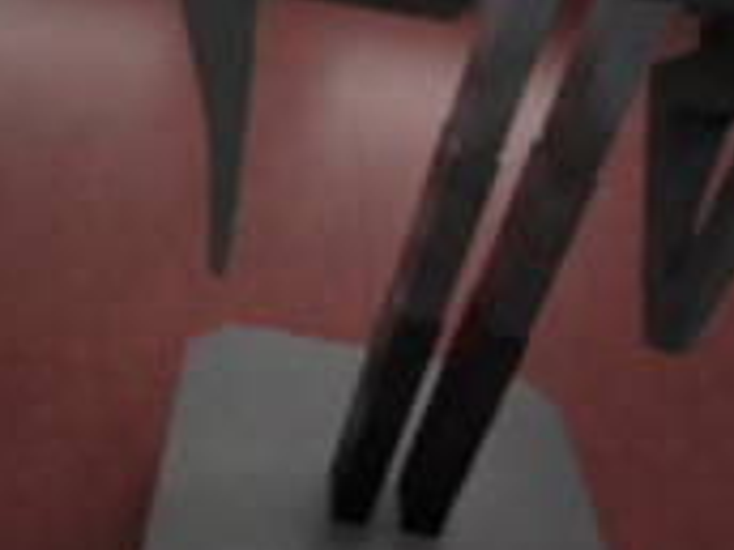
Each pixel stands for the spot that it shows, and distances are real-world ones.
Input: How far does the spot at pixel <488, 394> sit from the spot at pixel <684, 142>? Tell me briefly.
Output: ~76.7cm
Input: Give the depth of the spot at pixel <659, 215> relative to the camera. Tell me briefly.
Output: Roughly 20.7cm from the viewpoint.
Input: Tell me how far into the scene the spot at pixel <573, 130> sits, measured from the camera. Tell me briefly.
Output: Estimated at 76.4cm.
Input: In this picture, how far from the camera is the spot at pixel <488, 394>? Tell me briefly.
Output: Close to 96.0cm.
